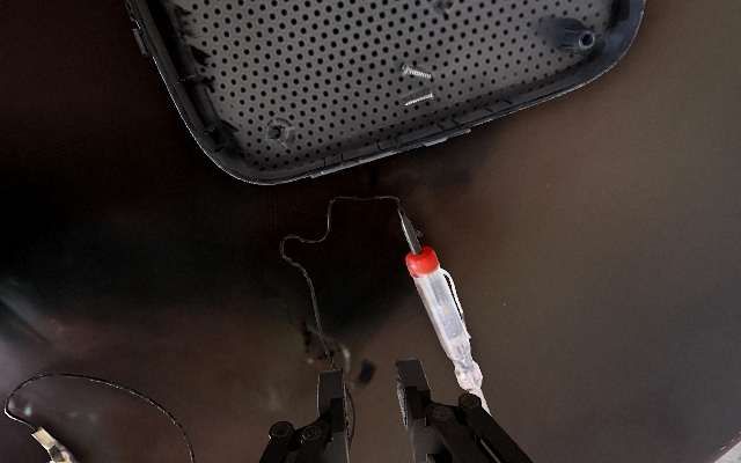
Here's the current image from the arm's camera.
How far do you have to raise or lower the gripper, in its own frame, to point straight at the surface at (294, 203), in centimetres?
It's 5.1 centimetres up in the gripper's frame.
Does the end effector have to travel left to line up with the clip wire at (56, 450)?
yes
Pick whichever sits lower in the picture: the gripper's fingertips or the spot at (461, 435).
The spot at (461, 435) is lower in the picture.
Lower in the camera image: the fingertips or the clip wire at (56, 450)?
In the camera image, the clip wire at (56, 450) appears lower than the fingertips.
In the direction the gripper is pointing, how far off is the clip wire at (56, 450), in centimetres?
Still 4.8 centimetres.
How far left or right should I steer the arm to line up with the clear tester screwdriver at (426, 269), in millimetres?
Estimate: 29 millimetres to the right.
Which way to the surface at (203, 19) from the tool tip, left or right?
I'm going with left.
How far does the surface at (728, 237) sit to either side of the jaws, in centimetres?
Roughly 18.0 centimetres to the right.
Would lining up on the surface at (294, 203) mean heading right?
no
